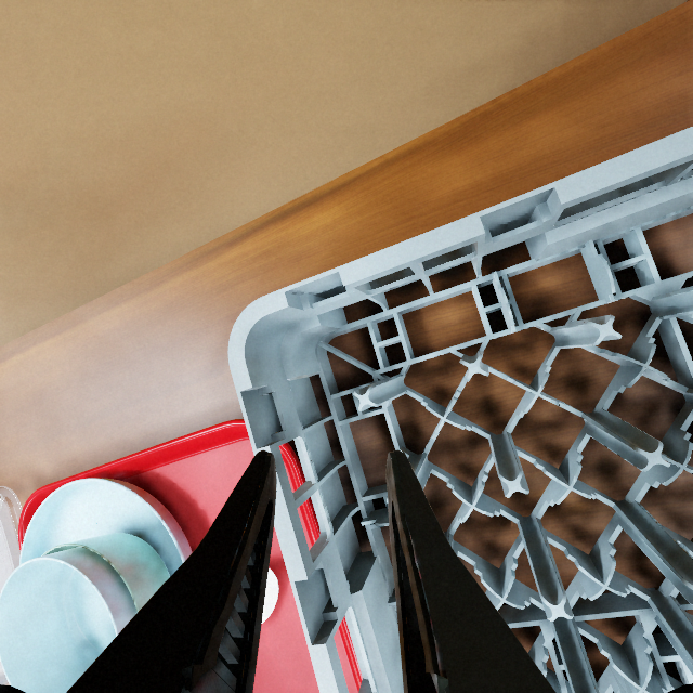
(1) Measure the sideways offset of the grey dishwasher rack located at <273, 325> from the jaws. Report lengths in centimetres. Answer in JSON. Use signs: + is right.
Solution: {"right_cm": -3.6}
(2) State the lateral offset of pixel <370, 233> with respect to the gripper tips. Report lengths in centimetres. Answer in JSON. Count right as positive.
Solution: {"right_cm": 2.2}
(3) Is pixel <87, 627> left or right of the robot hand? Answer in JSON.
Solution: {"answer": "left"}
